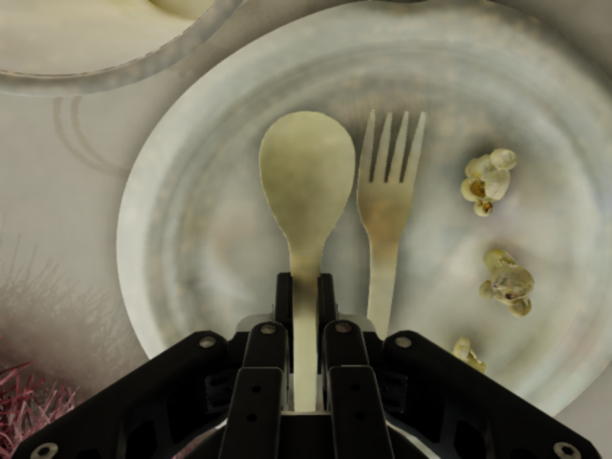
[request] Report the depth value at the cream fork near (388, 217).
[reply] Roughly 19.1 cm from the viewpoint.
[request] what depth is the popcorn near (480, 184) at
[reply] Roughly 17.9 cm.
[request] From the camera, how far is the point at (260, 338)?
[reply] It's about 13.4 cm away.
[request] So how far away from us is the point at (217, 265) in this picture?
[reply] Estimated at 20.7 cm.
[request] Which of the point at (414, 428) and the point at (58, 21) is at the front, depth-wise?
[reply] Pretty sure it's the point at (58, 21).
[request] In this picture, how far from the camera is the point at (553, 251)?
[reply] The camera is 20.2 cm from the point at (553, 251).
